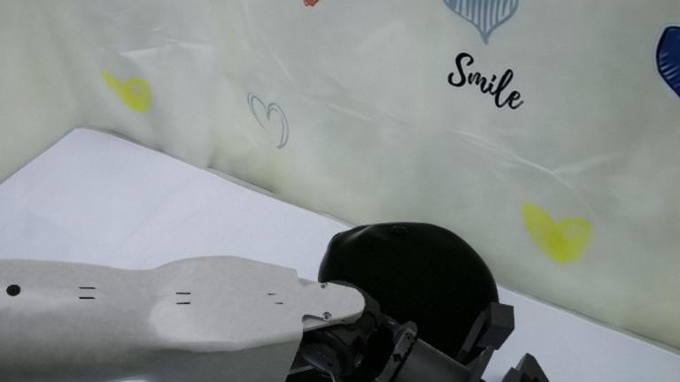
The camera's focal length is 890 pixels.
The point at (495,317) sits 80.4 centimeters from the camera.
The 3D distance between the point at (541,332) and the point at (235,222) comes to 40.2 centimeters.
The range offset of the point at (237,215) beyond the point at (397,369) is 35.5 centimeters.
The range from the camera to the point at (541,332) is 93.8 centimeters.
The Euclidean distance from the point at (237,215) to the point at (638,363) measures 50.7 centimeters.
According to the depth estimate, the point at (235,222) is 111.3 centimeters from the camera.
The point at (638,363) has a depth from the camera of 89.8 centimeters.
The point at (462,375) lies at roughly 75.2 centimeters from the camera.
